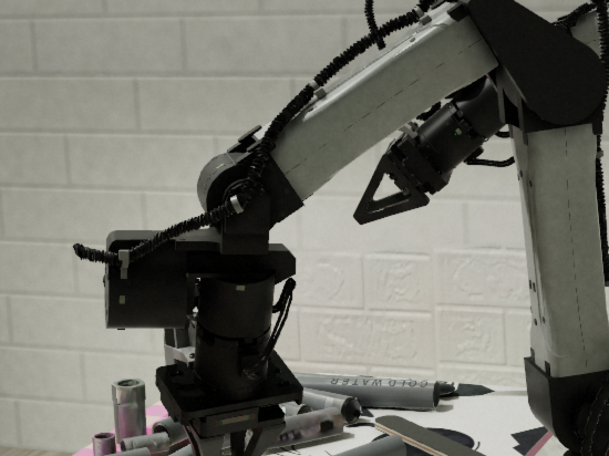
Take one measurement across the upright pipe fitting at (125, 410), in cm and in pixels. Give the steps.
Actual span ≈ 3.2 cm
Edge pixels: (114, 411), (145, 410)
Span in the image = √((145 - 114)² + (411 - 410)²) = 31 px
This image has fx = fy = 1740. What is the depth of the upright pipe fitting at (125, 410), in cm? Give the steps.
Distance from the camera = focal length · actual span / span in the image = 1740 · 3.2 / 31 = 179.6 cm
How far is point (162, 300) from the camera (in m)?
1.28
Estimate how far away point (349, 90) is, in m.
1.28
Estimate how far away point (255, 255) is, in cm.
130.3
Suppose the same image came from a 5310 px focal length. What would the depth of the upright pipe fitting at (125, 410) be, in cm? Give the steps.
Distance from the camera = focal length · actual span / span in the image = 5310 · 3.2 / 31 = 548.1 cm
